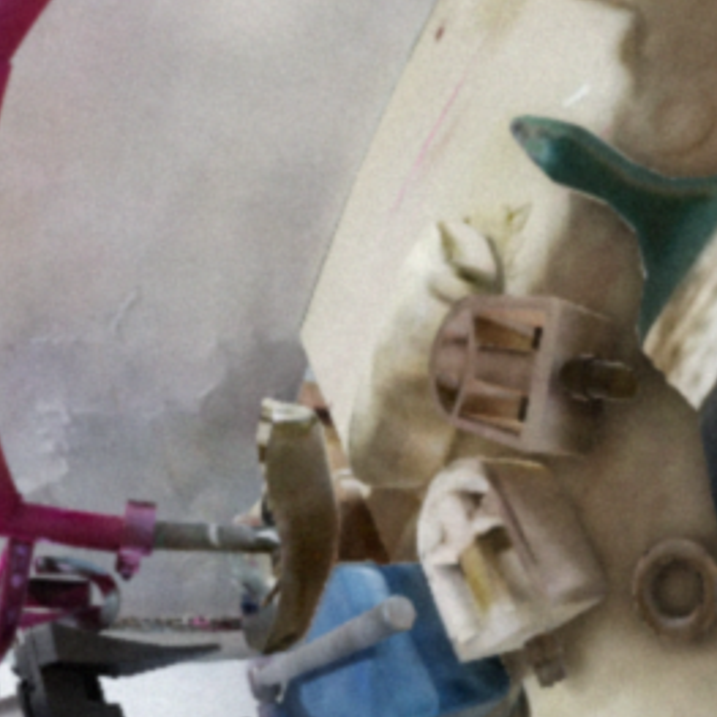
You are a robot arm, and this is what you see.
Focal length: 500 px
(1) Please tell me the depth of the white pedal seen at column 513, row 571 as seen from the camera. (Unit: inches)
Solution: 7.0 in
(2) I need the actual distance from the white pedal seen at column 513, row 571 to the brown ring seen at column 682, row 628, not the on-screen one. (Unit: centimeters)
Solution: 7.2 cm
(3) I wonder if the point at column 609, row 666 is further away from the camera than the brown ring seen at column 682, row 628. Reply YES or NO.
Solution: YES
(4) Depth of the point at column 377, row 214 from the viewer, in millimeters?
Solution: 400 mm
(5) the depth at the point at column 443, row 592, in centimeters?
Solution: 20.0 cm
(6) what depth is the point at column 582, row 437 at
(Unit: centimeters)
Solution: 18.0 cm
